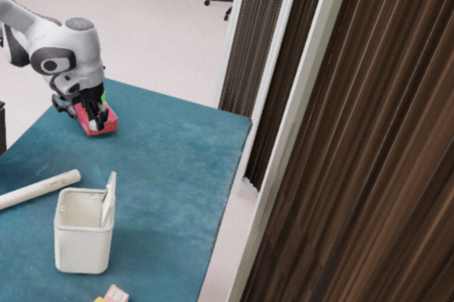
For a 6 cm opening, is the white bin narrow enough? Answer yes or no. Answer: no
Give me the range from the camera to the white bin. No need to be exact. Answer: 131 cm
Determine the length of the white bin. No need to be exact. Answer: 21 cm
